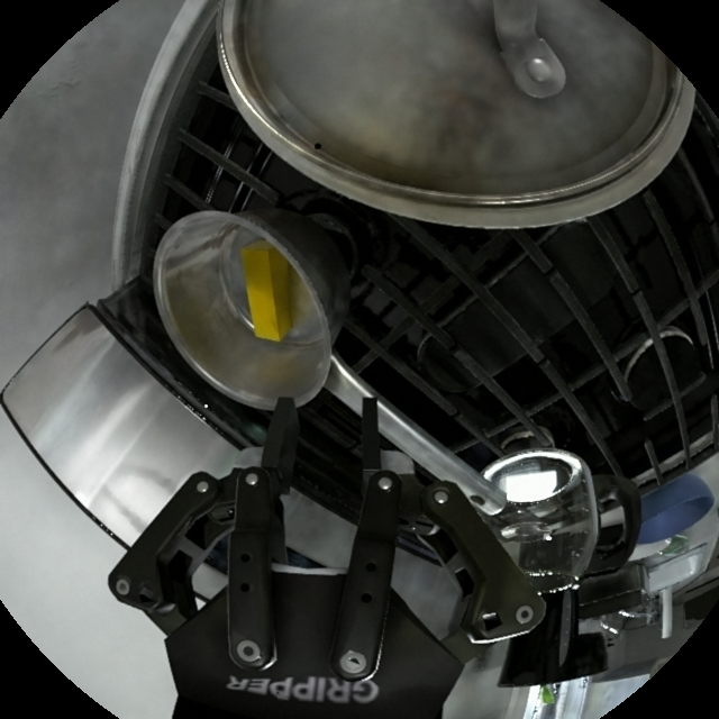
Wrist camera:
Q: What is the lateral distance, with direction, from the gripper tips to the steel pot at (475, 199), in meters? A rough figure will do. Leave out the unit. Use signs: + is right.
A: 0.05
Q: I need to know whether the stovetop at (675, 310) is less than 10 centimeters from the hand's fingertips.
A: nope
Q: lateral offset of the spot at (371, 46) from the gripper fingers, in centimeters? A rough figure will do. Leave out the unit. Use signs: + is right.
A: 2
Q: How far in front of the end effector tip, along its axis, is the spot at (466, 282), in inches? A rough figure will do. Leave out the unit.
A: 4
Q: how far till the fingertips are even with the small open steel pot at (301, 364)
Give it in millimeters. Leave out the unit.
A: 105
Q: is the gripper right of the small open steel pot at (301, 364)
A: yep
